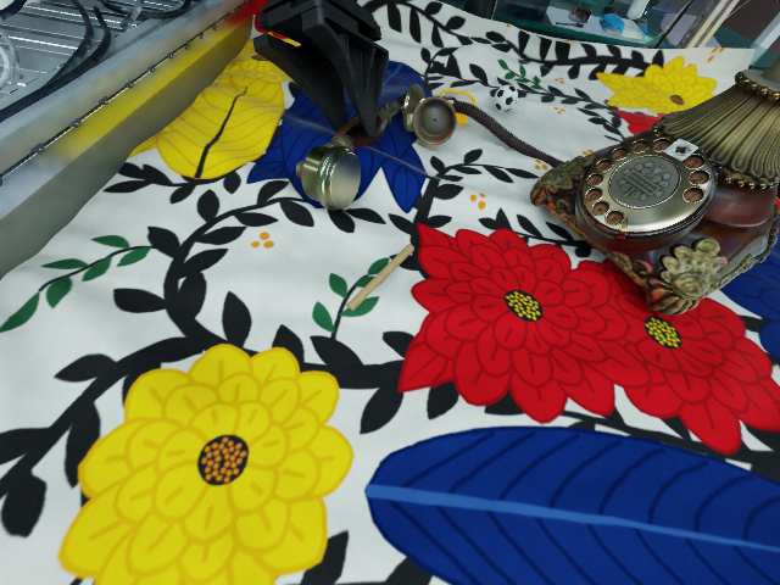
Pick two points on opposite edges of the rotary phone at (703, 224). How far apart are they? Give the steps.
Real size ≈ 15.4 cm
Endpoints: (653, 125), (732, 279)
Size in pixels = √((732 - 653)² + (279 - 125)²) = 173 px
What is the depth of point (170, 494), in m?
0.163
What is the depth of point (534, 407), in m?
0.218
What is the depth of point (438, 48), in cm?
57.3
